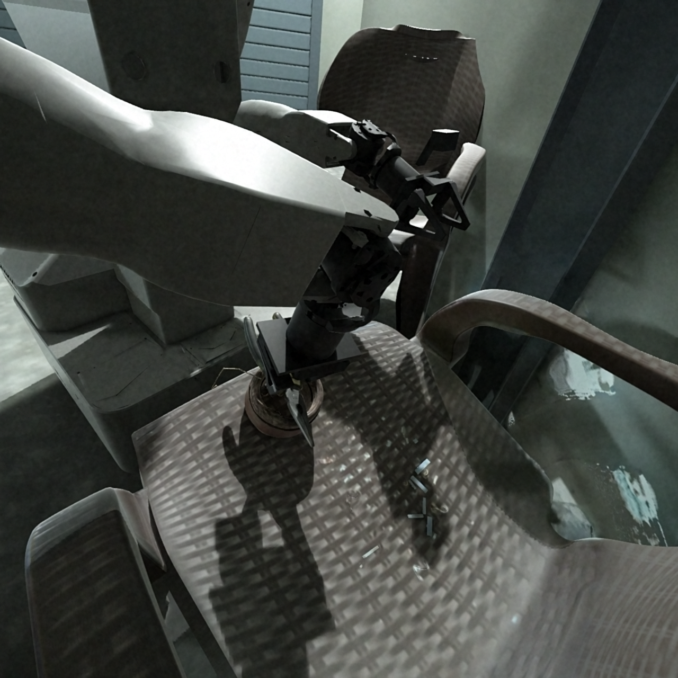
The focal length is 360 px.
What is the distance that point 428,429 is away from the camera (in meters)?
0.560

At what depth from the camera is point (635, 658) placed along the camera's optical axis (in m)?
0.282

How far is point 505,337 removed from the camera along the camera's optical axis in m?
0.865

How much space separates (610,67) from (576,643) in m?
0.810

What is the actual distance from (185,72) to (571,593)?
2.512 feet

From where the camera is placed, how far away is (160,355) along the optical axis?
69.5 cm

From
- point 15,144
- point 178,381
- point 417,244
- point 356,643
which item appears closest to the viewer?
point 15,144

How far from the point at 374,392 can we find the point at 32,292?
651 mm

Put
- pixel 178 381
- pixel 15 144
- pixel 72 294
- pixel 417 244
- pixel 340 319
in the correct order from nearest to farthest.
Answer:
1. pixel 15 144
2. pixel 340 319
3. pixel 178 381
4. pixel 72 294
5. pixel 417 244

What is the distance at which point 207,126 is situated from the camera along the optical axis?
8.71 inches

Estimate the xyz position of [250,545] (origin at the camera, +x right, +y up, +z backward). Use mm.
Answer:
(-98, -228, -393)

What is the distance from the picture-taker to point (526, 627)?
0.384 meters

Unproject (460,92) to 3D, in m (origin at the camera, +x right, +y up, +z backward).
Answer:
(0.366, 0.742, -1.070)

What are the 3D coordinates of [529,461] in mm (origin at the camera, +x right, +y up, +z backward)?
(285, -183, -532)

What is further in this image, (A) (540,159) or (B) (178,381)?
(A) (540,159)

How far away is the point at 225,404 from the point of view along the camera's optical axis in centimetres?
49.5

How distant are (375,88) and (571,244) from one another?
0.887m

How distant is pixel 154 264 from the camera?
21.6 centimetres

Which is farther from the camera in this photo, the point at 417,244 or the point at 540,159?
the point at 417,244

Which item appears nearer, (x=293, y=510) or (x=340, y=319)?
(x=340, y=319)

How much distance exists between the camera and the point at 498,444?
0.549m

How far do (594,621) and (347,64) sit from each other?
1.415 m

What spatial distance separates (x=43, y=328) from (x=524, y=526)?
91.1 centimetres
